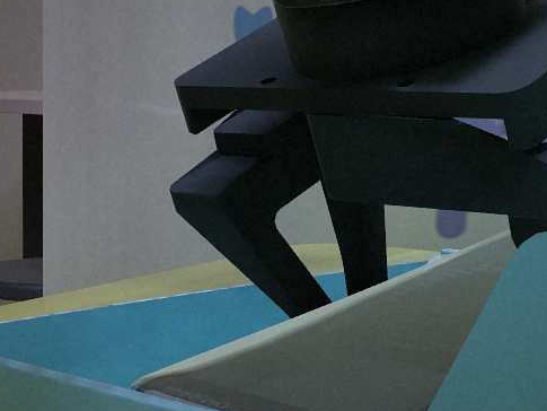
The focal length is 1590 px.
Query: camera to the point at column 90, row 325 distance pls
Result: Maybe 0.423 meters.
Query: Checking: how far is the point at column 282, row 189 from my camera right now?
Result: Close to 0.408 meters.
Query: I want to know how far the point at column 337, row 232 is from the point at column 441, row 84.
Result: It's about 0.108 meters.
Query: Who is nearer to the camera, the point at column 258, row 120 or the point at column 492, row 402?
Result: Should be the point at column 492, row 402.
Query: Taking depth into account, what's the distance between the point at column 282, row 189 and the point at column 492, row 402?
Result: They're about 0.158 meters apart.
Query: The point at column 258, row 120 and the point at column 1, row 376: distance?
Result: Approximately 0.110 meters.
